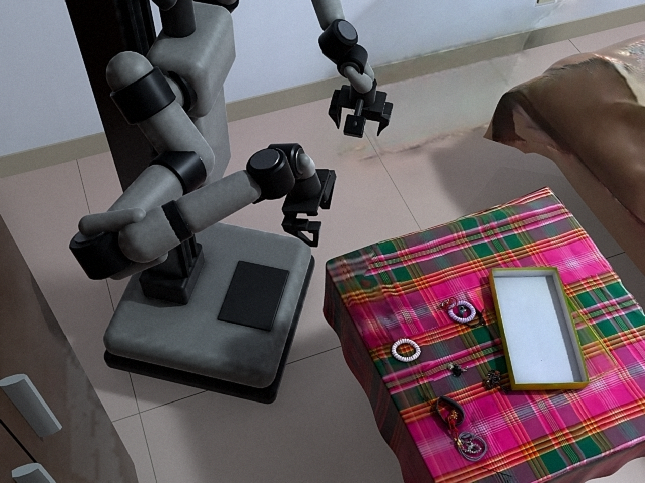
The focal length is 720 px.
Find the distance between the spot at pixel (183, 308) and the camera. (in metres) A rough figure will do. About 2.0 m
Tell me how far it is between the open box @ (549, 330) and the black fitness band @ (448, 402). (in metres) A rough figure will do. About 0.3 m
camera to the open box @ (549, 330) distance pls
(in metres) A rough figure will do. About 1.6 m
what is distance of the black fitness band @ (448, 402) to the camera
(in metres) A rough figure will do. About 1.5 m
